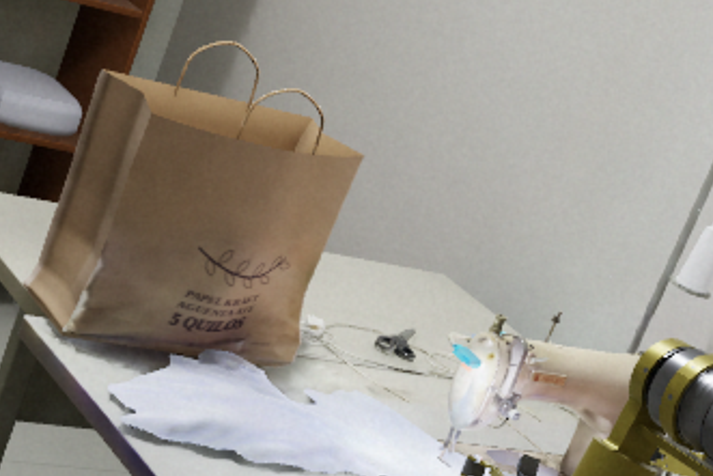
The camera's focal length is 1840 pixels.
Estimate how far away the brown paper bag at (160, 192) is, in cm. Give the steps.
Actual size ~ 43.0 cm
Endpoints: (71, 163), (324, 248)
Size in pixels = sqrt((324 - 71)**2 + (248 - 163)**2) = 267 px
Distance = focal length * actual size / size in pixels = 1840 * 43.0 / 267 = 296.3 cm
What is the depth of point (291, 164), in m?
2.81
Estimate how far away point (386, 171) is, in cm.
446.4
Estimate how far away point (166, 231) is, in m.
2.78
